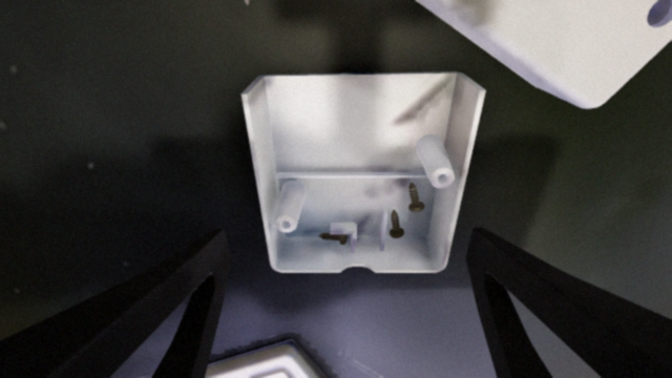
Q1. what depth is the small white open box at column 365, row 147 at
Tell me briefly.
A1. The small white open box at column 365, row 147 sits about 109 millimeters away.

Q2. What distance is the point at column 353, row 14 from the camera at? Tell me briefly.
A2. 90 millimeters or so.

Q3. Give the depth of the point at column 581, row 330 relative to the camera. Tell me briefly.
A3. That's 63 millimeters.

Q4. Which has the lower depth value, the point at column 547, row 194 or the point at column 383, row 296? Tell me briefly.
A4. The point at column 547, row 194, I think.

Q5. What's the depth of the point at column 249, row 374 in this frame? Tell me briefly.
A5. It's about 162 millimeters away.

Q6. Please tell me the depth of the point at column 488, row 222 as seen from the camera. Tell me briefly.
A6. Looks like 127 millimeters.

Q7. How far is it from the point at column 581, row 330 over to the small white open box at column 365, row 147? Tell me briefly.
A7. Roughly 70 millimeters in a straight line.

